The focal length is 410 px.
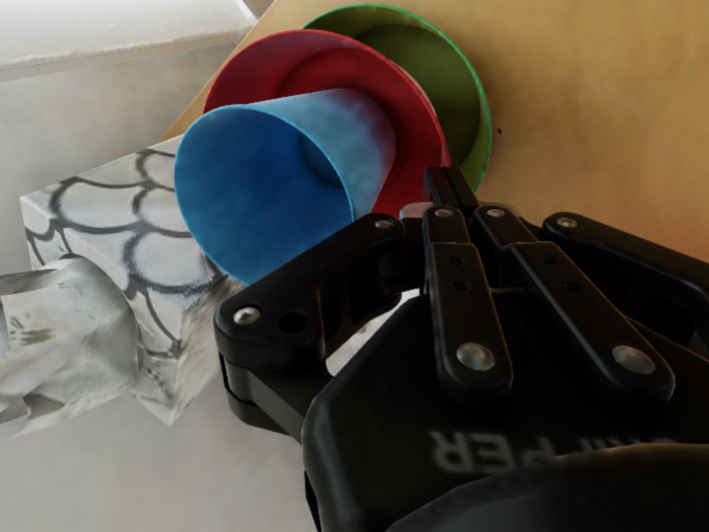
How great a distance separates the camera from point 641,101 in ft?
0.59

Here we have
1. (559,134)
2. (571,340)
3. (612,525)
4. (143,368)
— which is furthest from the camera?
(143,368)

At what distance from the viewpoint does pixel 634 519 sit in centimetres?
3.7

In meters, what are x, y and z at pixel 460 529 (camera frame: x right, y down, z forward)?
(0.009, 0.022, 0.043)

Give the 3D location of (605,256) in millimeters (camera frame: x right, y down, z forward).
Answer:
(65, -5, 109)

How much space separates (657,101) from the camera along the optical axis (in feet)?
0.58

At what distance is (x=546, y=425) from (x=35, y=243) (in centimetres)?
26.3

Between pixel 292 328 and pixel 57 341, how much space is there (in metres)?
0.16

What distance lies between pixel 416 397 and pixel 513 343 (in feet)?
0.08

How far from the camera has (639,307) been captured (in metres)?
0.11

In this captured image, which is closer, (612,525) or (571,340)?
(612,525)

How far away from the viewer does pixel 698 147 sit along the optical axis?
0.18 metres

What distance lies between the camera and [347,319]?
0.12 metres

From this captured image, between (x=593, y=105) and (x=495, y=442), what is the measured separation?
184 millimetres

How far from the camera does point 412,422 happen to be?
0.239 feet

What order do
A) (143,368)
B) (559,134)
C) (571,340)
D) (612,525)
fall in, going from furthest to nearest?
(143,368)
(559,134)
(571,340)
(612,525)

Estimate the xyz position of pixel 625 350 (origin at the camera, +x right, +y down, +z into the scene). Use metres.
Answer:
(0.045, 0.012, 0.074)

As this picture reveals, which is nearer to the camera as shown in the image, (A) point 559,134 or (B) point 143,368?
(A) point 559,134

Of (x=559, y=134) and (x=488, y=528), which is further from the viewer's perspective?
(x=559, y=134)

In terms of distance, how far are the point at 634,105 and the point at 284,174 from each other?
17.1 cm

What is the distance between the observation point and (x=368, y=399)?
0.250 feet

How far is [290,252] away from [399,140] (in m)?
0.08

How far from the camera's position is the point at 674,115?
17.8cm
